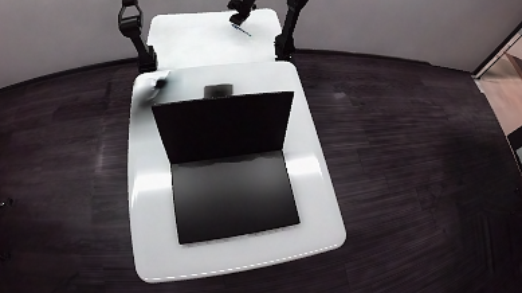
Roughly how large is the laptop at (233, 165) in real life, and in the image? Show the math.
Actual span ≈ 37.9 cm
Edges: (170, 174), (284, 158)
Apparent span = √((284 - 170)² + (174 - 158)²) = 115 px
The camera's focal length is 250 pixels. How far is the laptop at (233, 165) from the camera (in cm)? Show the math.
Distance from the camera = focal length · actual span / apparent span = 250 · 37.9 / 115 = 82.4 cm
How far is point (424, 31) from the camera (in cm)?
211.6
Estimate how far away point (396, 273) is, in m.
1.50
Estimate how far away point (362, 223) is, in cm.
160.9
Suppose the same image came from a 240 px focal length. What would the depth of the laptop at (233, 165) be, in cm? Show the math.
Distance from the camera = focal length · actual span / apparent span = 240 · 37.9 / 115 = 79.1 cm
